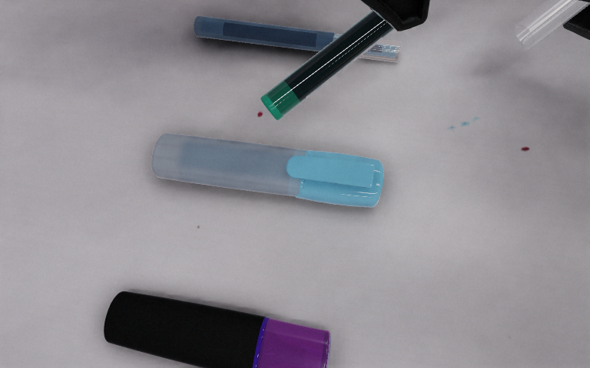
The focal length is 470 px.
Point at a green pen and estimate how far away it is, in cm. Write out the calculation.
Pixel: (309, 72)
Endpoints: (318, 53), (335, 75)
Apparent span = √((335 - 318)² + (75 - 53)²) = 28 px
Real span ≈ 1.1 cm
Distance from the camera = focal length · real span / apparent span = 470 · 1.1 / 28 = 18.5 cm
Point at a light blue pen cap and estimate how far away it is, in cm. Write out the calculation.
Pixel: (339, 175)
Endpoints: (286, 172), (382, 184)
Apparent span = √((382 - 286)² + (184 - 172)²) = 97 px
Real span ≈ 4.6 cm
Distance from the camera = focal length · real span / apparent span = 470 · 4.6 / 97 = 22.3 cm
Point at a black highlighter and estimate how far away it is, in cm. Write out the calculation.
Pixel: (134, 313)
Endpoints: (106, 316), (261, 347)
Apparent span = √((261 - 106)² + (347 - 316)²) = 158 px
Real span ≈ 7.5 cm
Distance from the camera = focal length · real span / apparent span = 470 · 7.5 / 158 = 22.3 cm
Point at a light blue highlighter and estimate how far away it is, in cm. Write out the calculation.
Pixel: (174, 160)
Endpoints: (152, 153), (286, 171)
Apparent span = √((286 - 152)² + (171 - 153)²) = 135 px
Real span ≈ 7.0 cm
Distance from the camera = focal length · real span / apparent span = 470 · 7.0 / 135 = 24.4 cm
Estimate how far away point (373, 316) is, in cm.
22.0
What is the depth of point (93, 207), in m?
0.25
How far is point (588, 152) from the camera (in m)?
0.23
